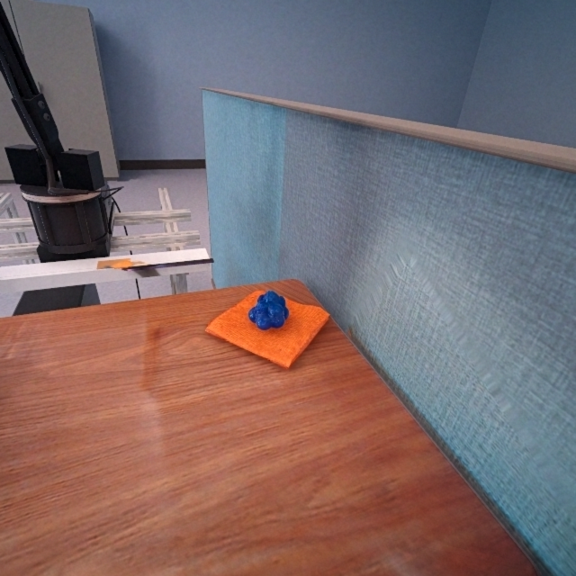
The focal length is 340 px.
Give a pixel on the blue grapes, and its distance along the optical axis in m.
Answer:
(267,311), 0.378 m

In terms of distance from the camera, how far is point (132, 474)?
244 mm

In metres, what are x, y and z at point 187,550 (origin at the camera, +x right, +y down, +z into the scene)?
(-0.060, 0.157, 0.207)

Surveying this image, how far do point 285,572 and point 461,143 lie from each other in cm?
28.4

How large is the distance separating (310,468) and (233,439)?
0.208ft

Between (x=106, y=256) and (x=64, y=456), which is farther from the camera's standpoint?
(x=106, y=256)

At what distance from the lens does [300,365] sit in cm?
34.9

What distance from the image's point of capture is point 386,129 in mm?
294

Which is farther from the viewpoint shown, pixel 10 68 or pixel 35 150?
pixel 35 150

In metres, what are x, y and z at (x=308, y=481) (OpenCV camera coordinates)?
(0.015, 0.139, 0.248)

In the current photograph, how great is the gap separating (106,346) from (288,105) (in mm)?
397

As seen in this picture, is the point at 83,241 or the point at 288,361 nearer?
the point at 288,361

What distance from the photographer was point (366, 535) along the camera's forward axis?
0.220m

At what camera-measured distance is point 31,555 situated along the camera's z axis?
7.87 inches

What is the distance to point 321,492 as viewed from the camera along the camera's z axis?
9.49 inches

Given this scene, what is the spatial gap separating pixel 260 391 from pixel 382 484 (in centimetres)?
12.5

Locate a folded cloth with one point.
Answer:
(272, 343)

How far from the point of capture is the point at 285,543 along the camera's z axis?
21.3cm

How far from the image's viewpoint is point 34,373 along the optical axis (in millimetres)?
319
